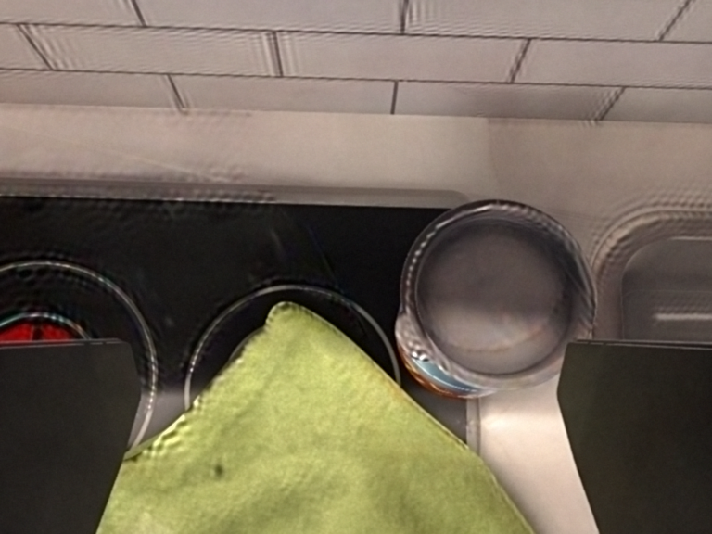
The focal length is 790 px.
The surface at 400,507 is how far from the surface at 301,399? Measure in cm. Round it. 6
Is the surface at 119,416 nearer the camera than the surface at 618,113 is? (Y/N) Y
Please give distance of the surface at 646,308 from the surface at 447,157. Measure in cm. Round it. 13
Tell me if the surface at 447,157 is nearer to the camera than 16 centimeters. (Y/N) N
Quick one: the surface at 646,308 or the surface at 400,507, which is farther out from the camera? surface at 646,308
